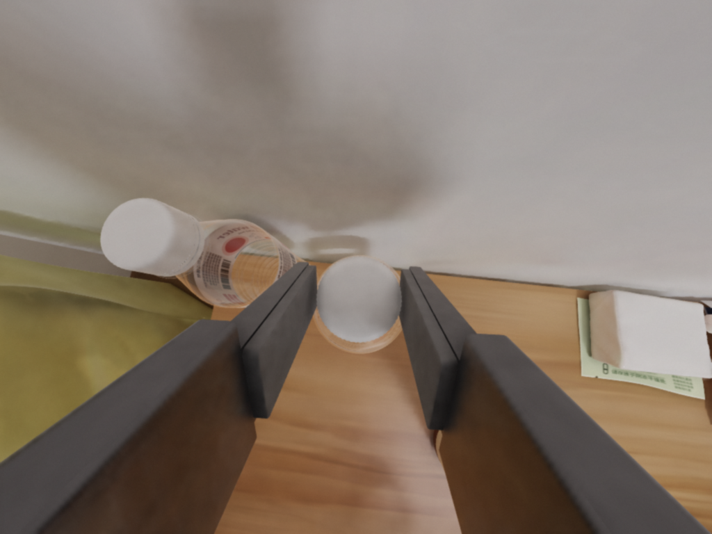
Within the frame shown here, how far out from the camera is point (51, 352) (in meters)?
0.19

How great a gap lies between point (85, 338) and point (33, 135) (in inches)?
8.45

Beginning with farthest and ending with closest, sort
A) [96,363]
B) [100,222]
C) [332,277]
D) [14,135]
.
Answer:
1. [100,222]
2. [96,363]
3. [14,135]
4. [332,277]

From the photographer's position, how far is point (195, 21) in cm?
4.9

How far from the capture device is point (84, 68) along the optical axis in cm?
6.3

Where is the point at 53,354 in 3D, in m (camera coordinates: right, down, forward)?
(-0.261, 0.075, 0.190)

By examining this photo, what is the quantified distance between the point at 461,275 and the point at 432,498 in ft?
0.89

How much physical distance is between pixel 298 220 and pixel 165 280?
47.3 cm

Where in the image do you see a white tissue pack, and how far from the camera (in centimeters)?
[654,336], 24.2 centimeters

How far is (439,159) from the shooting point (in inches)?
3.27

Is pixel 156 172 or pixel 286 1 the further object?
pixel 156 172

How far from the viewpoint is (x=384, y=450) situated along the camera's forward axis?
10.42 inches

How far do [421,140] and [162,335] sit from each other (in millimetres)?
382

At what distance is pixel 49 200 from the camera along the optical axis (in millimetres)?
187

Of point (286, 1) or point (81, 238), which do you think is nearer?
point (286, 1)

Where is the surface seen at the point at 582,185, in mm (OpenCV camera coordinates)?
(91, -33, 89)

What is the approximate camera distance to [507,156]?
7.8cm

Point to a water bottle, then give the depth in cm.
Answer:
(232,267), 12.3 cm

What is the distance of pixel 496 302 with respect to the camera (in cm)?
29.0
